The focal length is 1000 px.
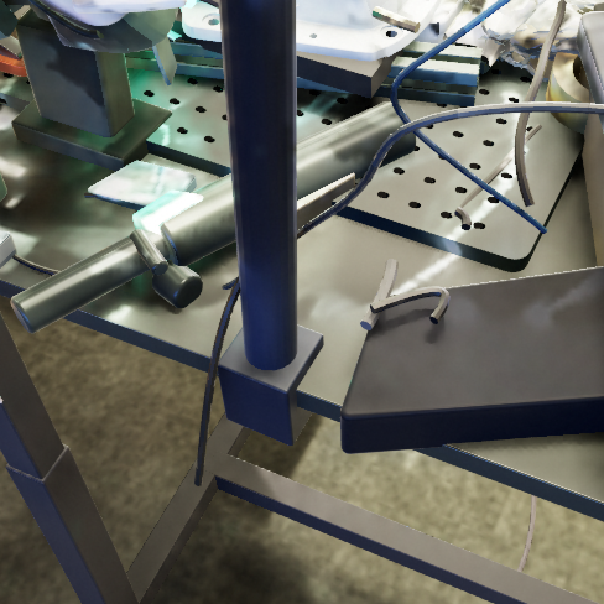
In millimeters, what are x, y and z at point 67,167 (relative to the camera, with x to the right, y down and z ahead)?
(-175, -100, 747)

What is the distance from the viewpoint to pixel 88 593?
121.5 centimetres

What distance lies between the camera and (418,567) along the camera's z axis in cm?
136.8

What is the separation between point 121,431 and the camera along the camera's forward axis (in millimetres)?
1649

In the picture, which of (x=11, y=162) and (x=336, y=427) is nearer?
(x=11, y=162)

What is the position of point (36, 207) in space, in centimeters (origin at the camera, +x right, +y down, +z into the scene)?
(-19.1, -6.8, 72.1)

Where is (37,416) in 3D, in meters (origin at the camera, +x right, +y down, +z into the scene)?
(-0.251, 0.109, 0.953)

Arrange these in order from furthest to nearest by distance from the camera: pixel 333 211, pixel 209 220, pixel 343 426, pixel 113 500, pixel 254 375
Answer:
pixel 113 500 → pixel 209 220 → pixel 254 375 → pixel 343 426 → pixel 333 211

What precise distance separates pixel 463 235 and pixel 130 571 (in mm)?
874

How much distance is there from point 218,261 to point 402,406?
0.616 feet

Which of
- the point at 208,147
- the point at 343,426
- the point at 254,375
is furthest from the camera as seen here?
the point at 208,147

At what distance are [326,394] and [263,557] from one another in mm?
952

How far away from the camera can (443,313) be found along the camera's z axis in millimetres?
575

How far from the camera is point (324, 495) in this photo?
55.86 inches

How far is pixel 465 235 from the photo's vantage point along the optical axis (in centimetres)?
66.7

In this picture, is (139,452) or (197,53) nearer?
(197,53)

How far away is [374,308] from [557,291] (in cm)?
11.7

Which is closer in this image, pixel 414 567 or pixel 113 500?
pixel 414 567

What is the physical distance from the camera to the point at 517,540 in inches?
59.20

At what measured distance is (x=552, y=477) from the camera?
564 millimetres

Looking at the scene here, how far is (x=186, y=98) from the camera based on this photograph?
77.1cm

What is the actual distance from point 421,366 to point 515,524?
3.369 ft

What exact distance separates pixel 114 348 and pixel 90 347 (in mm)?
42
